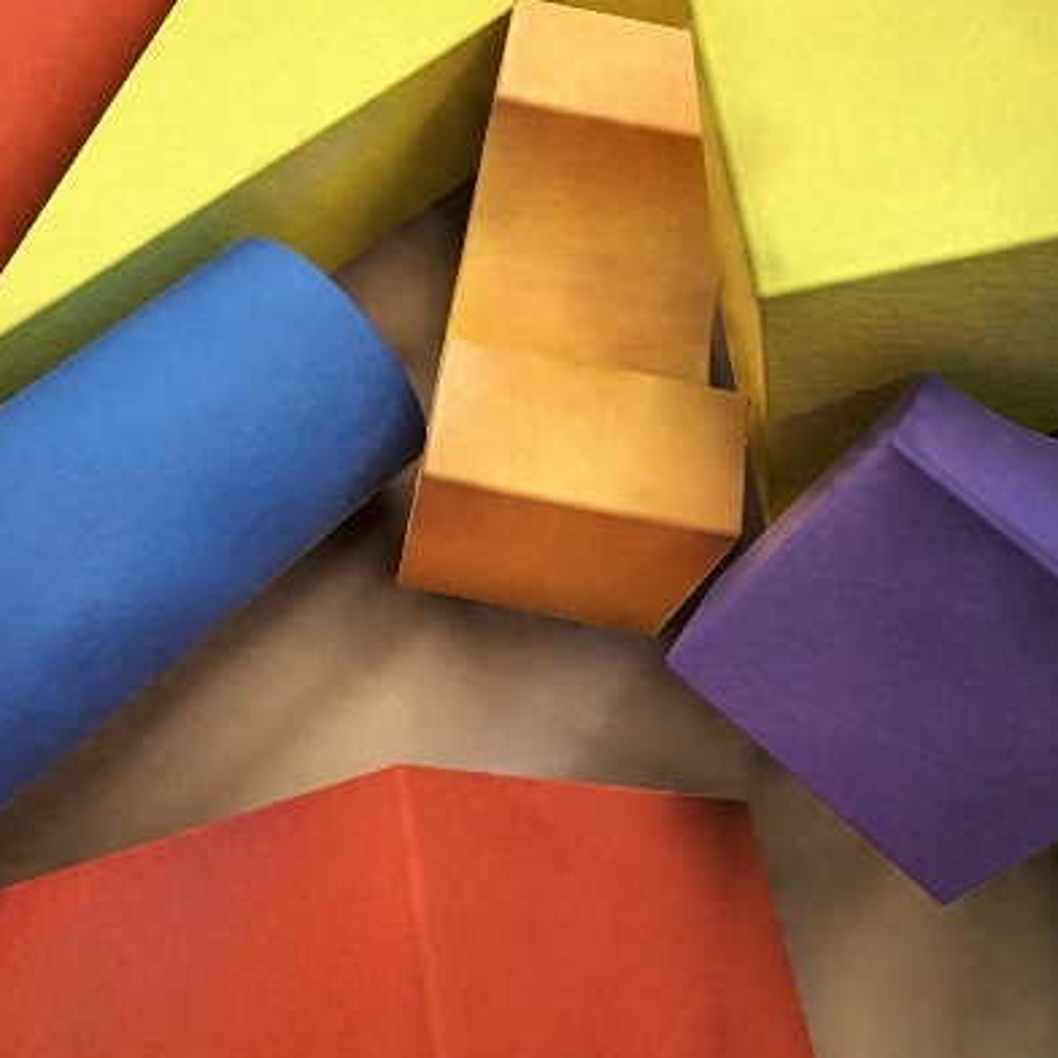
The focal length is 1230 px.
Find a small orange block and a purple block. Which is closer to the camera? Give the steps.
Small orange block: at (587, 260), depth ~ 17.5 cm
Purple block: at (994, 605), depth ~ 11.0 cm
Comparison: 11.0 < 17.5
Closer to the camera: purple block
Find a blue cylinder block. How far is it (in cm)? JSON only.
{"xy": [125, 500], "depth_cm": 13.5}
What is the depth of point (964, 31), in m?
0.116
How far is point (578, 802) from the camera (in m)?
0.128
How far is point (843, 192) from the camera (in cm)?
11.2
